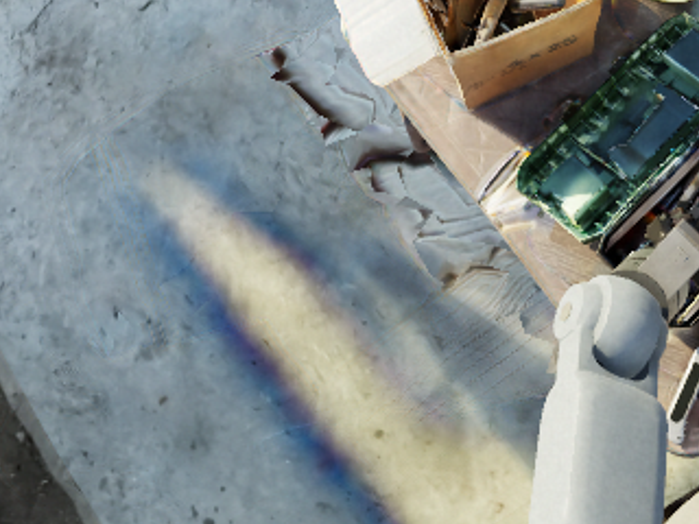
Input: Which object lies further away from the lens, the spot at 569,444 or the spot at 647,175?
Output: spot at 647,175
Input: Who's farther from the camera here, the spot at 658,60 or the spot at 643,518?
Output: spot at 658,60
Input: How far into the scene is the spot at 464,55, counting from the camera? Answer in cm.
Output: 90.1
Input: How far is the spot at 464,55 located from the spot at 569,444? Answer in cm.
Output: 45.6
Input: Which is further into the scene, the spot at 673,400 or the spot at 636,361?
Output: spot at 673,400
